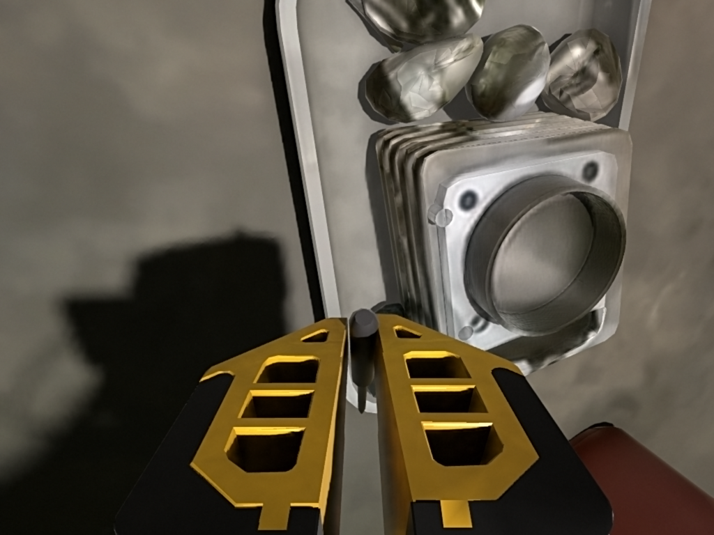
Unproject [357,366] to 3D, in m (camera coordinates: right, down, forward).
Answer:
(0.000, 0.025, 0.132)

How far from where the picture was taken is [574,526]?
6.5cm

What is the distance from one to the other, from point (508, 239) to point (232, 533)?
20.1cm

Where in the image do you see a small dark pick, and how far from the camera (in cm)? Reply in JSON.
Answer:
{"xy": [365, 320], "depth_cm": 11.3}

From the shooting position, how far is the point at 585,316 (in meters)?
0.29

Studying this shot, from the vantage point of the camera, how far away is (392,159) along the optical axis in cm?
25.5

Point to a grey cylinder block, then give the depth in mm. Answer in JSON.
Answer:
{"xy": [526, 265], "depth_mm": 249}

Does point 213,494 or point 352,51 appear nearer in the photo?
point 213,494

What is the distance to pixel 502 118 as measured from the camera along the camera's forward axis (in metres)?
0.26

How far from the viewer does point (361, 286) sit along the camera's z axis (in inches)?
12.51

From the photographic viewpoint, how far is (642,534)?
1.211ft

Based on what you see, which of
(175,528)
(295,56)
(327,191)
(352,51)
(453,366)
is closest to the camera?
(175,528)

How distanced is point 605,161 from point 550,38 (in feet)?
0.31

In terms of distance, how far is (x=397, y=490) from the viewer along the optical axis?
8.5 centimetres

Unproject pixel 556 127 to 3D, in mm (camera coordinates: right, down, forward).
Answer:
(97, -68, 255)

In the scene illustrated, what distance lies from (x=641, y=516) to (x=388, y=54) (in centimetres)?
36.1

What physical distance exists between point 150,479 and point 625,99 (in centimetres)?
30.0

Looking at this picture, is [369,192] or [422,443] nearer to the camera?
[422,443]

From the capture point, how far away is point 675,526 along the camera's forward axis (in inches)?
14.32
